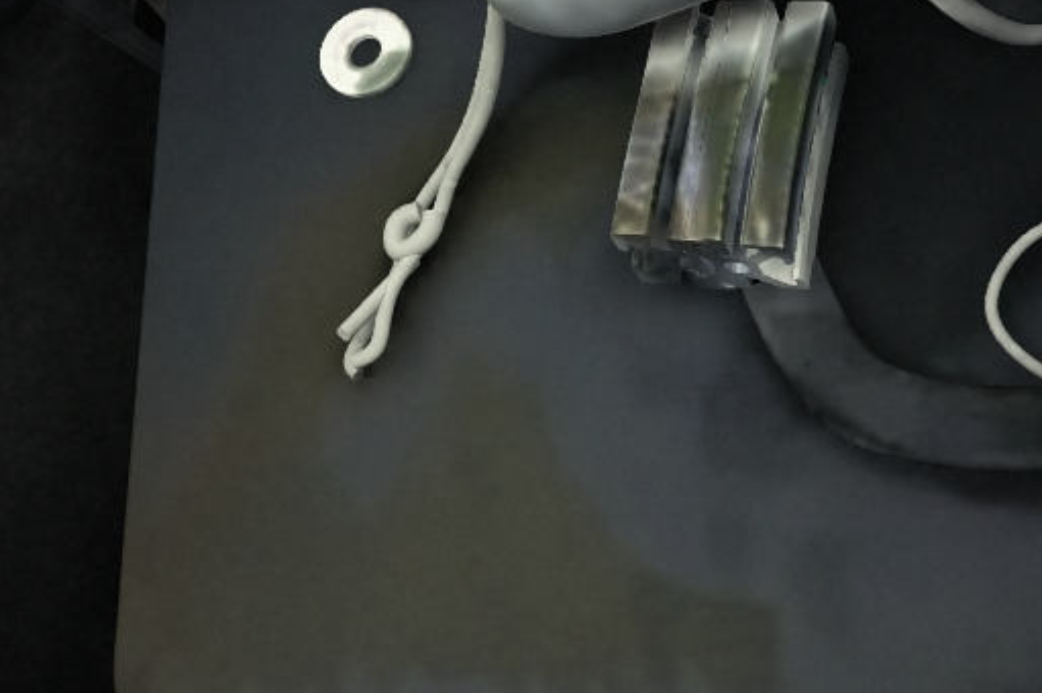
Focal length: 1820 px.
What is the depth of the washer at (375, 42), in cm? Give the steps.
Real size: about 1.9 cm
Opposite edges: (332, 86), (400, 18)
Size in the image = sqrt((400 - 332)^2 + (86 - 18)^2) = 96 px
Depth = focal length * real size / size in the image = 1820 * 1.9 / 96 = 36.0 cm
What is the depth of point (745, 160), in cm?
32.0
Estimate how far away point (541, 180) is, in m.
0.350
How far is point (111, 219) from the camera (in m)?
1.414
